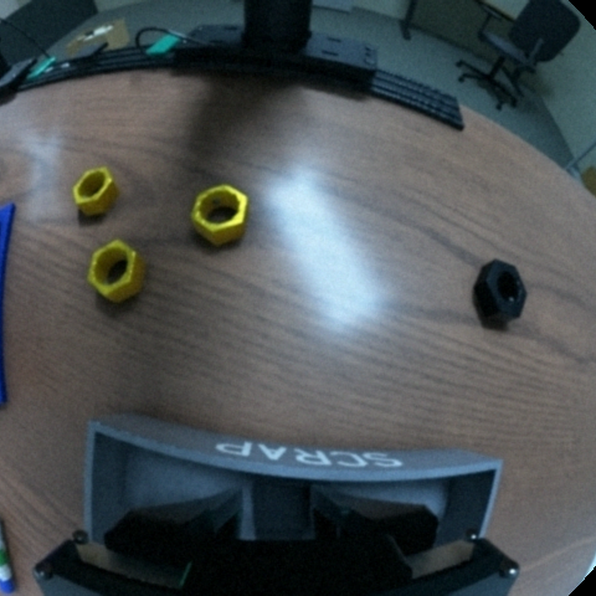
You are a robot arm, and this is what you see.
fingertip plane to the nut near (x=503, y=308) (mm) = 10
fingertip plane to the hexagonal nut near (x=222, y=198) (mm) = 20
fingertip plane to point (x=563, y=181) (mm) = 56
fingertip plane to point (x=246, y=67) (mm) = 49
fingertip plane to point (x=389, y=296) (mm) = 26
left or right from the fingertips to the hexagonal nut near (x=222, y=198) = left
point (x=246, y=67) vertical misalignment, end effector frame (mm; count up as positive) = 333
